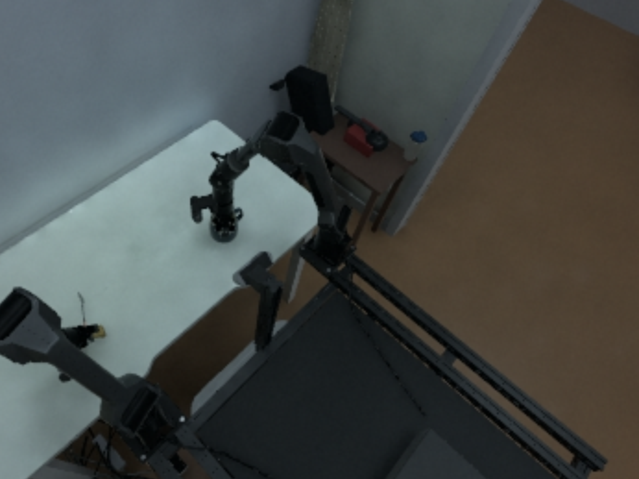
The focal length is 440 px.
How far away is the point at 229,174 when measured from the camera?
1044mm

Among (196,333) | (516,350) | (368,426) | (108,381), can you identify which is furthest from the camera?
(516,350)

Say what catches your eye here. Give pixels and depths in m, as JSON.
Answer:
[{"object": "table", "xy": [392, 172], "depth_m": 1.876}]

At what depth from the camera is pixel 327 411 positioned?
1.02 metres

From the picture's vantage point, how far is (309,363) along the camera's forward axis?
3.531 feet

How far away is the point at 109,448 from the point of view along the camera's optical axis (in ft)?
4.93

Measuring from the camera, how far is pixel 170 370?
6.018ft

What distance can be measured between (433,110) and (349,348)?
3.570 ft

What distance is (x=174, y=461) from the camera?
3.972 feet

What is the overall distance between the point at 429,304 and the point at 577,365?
28.15 inches

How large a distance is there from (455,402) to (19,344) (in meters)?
0.94

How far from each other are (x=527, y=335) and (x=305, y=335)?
1.54m

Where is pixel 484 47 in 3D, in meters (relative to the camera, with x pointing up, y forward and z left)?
(0.633, 1.505, -0.535)

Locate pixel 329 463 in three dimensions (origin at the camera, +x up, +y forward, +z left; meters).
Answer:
(-0.492, 0.969, -0.018)

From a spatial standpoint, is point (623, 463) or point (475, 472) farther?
point (623, 463)

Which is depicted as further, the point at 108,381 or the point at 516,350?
the point at 516,350

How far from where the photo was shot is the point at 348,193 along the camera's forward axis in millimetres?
2425

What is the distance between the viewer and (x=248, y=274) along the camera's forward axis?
2.630ft
